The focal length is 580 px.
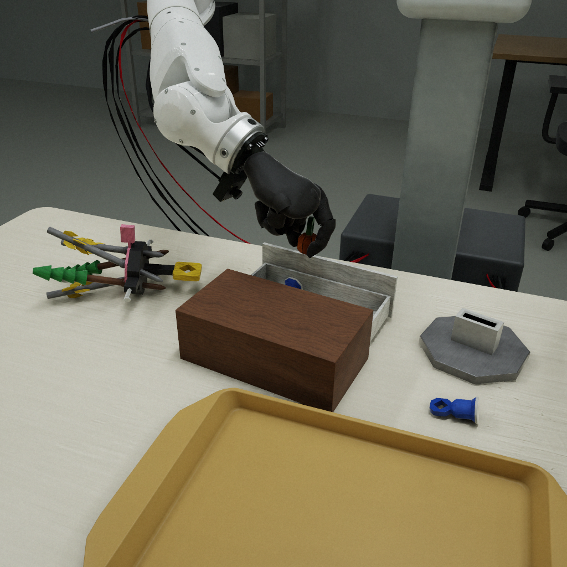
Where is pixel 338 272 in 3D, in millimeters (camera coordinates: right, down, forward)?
(82, -17, 869)

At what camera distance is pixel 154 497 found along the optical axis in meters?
0.562

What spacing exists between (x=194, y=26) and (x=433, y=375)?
1.941ft

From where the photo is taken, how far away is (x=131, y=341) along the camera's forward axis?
81.7 cm

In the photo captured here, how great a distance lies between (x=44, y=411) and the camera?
27.41 inches

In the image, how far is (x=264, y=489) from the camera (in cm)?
59.6

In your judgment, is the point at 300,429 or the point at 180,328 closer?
the point at 300,429

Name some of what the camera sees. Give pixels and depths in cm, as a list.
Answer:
- bell (456,408): 68.2 cm
- stand (470,360): 76.5 cm
- black pink octagonal hub (132,256): 88.1 cm
- dark brown box (279,339): 69.2 cm
- dead stem (85,242): 88.6 cm
- fir stem (62,274): 85.5 cm

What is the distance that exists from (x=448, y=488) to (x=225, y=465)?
0.769 feet

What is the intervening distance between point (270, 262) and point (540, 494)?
505 mm

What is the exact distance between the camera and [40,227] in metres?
1.126

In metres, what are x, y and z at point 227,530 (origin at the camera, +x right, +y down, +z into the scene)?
(-0.053, 0.236, 0.554)

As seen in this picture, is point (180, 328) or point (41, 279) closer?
point (180, 328)

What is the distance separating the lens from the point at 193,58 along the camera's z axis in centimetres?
77.3

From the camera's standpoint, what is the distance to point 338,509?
1.891 feet

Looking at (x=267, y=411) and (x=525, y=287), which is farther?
(x=525, y=287)

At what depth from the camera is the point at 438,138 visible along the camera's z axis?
1.040m

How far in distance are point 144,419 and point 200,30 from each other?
55.0 cm
